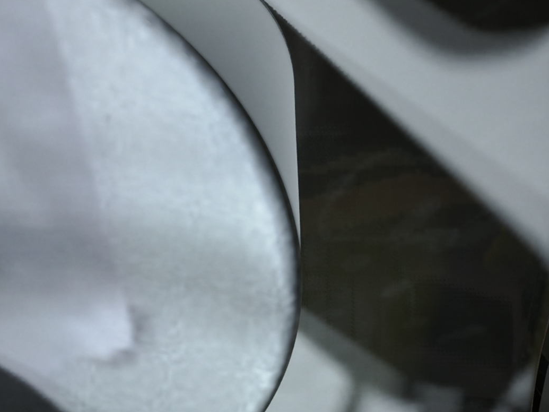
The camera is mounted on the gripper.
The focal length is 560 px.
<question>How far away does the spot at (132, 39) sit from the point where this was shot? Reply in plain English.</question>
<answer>Approximately 5.7 centimeters.</answer>
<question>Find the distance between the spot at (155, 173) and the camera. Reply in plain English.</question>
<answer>6.3 centimeters from the camera.</answer>
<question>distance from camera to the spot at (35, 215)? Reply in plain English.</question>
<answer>The depth is 6.5 centimeters.</answer>
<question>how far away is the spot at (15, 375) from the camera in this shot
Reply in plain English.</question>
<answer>Estimated at 7.4 centimeters.</answer>
